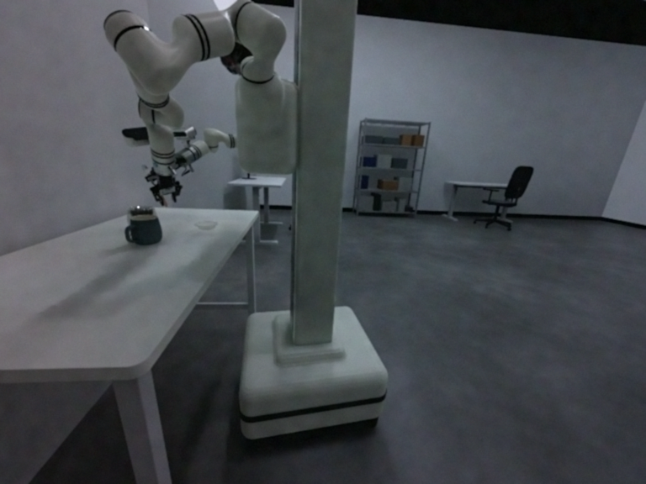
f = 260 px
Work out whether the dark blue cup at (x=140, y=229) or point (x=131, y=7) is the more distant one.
Point (x=131, y=7).
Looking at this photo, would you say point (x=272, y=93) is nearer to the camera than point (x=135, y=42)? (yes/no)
No.
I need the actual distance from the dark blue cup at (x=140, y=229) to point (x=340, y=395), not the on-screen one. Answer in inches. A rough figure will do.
35 inches.
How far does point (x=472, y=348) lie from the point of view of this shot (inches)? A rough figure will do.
62 inches.
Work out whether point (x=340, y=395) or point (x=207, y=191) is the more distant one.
Point (x=207, y=191).
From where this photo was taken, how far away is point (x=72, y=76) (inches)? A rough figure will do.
38 inches.
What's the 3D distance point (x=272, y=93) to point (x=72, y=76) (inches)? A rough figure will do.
35 inches.
